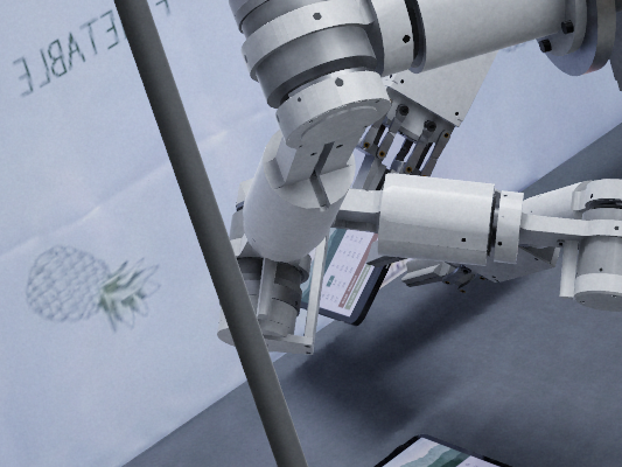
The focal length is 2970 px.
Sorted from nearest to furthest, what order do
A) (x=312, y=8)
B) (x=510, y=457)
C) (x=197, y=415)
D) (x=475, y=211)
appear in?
(x=312, y=8) → (x=475, y=211) → (x=510, y=457) → (x=197, y=415)

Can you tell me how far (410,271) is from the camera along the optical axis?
2.863 metres

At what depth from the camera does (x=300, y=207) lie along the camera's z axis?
2310 mm

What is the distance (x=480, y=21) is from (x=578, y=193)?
1.309 feet

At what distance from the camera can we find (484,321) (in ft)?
10.074

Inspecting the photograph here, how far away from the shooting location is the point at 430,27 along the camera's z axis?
2.206 m

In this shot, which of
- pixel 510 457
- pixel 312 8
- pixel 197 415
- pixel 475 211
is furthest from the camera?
pixel 197 415

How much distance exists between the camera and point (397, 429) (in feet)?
9.643

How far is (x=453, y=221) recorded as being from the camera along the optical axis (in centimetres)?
252.7

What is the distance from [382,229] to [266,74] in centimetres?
36.8

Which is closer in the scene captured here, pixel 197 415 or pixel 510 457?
pixel 510 457

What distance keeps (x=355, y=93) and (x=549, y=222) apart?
411 mm

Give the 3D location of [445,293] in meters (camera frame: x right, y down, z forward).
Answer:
(0.142, 0.064, 3.144)

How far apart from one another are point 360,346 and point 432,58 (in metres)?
0.911

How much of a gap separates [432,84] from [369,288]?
0.754ft

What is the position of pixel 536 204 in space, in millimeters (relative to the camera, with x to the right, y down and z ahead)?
(200, -25, 2628)

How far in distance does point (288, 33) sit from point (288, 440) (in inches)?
11.82

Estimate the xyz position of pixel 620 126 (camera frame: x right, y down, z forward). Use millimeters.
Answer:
(350, -121, 3359)

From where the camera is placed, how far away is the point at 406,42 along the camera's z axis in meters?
2.209

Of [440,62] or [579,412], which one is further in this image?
[579,412]

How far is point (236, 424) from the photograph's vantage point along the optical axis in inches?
119.50

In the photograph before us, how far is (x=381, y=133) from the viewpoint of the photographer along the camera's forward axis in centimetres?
297.7
